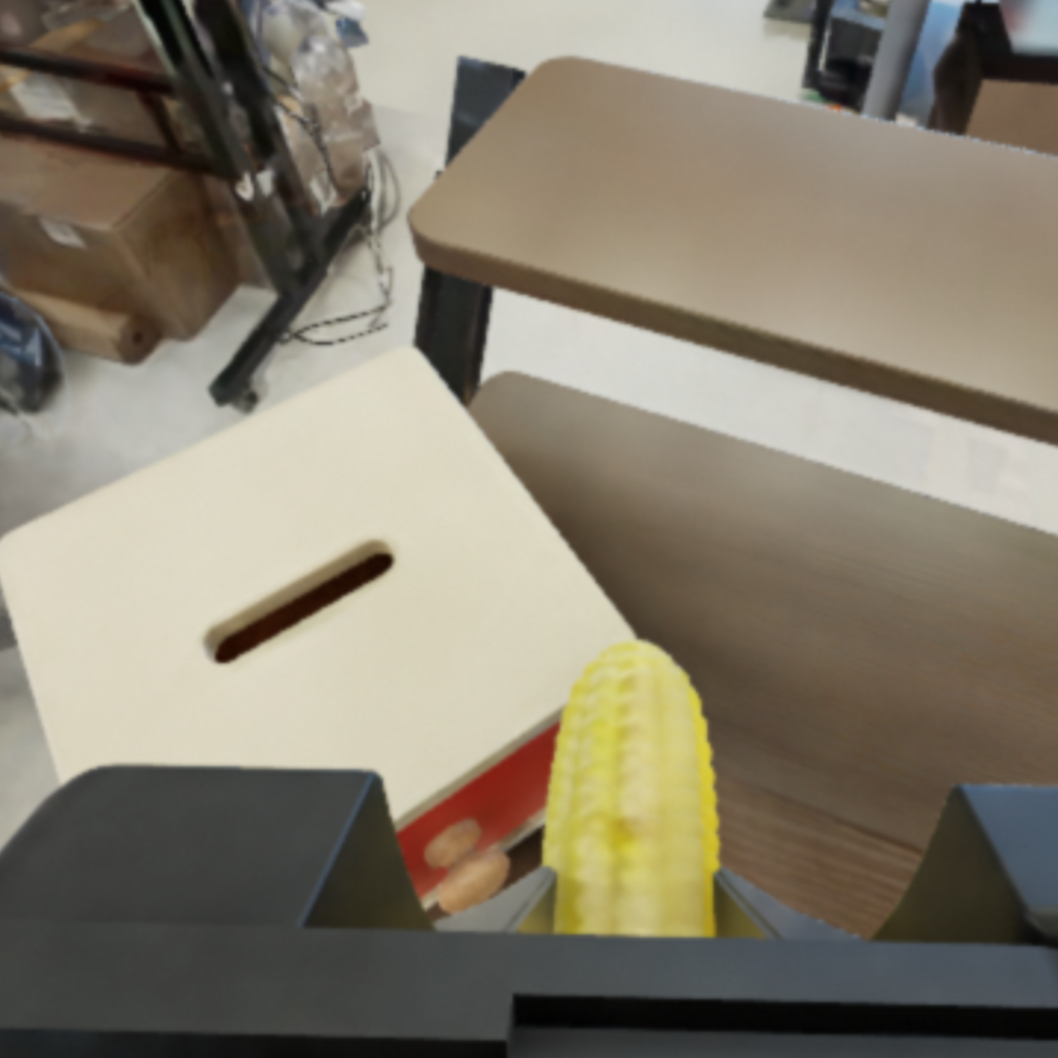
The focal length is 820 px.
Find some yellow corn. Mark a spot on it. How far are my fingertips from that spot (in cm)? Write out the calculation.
Where the fingertips would meet: pixel (630, 884), depth ≈ 15.1 cm
Yellow corn: pixel (635, 876), depth ≈ 13.4 cm
Forward = object depth − fingertip depth = 13.4 − 15.1 = -1.7 cm
Right of the fingertips ≈ 0.1 cm
Down from the fingertips ≈ -1.0 cm
Distance = √(forward² + right² + down²) = √((-1.7)² + 0.1² + (-1.0)²) = 2.0 cm
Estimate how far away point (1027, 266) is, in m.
0.307
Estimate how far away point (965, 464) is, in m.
1.273
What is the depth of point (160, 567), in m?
0.252
